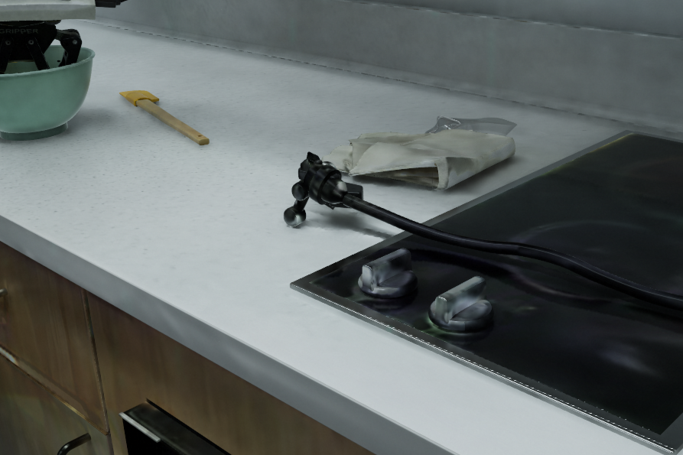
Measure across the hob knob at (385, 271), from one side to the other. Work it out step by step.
True size ≈ 3.1 cm
Edges: (379, 257), (396, 297)
Size in pixels = √((396 − 379)² + (297 − 257)²) = 43 px
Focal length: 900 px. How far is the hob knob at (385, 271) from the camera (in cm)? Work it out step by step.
Depth = focal length × true size / size in pixels = 900 × 3.1 / 43 = 64.9 cm
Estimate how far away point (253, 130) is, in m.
1.062
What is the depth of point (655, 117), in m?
1.022
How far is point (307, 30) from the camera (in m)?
1.391
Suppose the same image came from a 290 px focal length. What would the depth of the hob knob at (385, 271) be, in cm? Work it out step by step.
Depth = focal length × true size / size in pixels = 290 × 3.1 / 43 = 20.9 cm
